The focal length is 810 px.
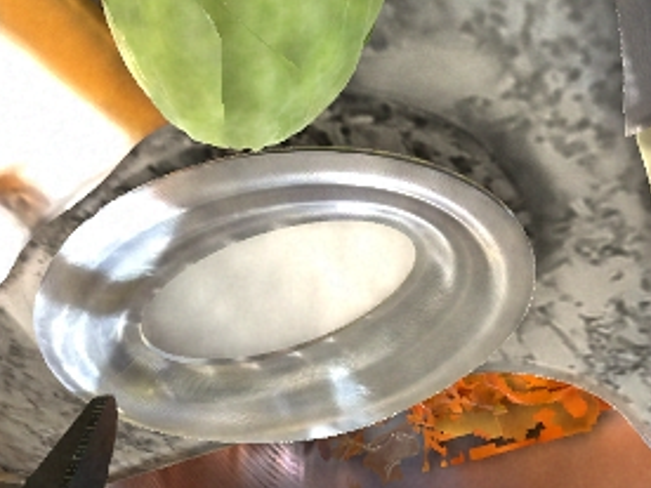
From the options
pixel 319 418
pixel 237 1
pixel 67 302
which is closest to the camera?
pixel 237 1

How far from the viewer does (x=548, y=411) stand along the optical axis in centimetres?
59.3

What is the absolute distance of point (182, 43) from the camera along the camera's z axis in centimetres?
17.3

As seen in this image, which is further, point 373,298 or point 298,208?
point 373,298

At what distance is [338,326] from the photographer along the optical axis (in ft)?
1.078

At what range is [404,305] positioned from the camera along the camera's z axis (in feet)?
1.014

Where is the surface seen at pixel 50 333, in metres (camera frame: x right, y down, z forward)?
(-0.113, 0.036, 0.345)

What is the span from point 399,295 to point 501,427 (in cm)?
34.5

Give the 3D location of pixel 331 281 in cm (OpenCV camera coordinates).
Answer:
(0.2, 1.4, 31.0)

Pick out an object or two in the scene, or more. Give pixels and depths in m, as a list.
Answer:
- oval steel tray (281,345): 0.344 m

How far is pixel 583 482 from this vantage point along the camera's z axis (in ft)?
1.832

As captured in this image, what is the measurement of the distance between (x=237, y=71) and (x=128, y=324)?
19.5 cm

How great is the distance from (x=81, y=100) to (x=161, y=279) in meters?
0.088

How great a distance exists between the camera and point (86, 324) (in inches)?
13.51

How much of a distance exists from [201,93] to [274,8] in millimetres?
30

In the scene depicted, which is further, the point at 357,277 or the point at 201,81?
the point at 357,277

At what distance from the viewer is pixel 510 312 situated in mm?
284

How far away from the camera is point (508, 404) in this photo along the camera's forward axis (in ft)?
1.996
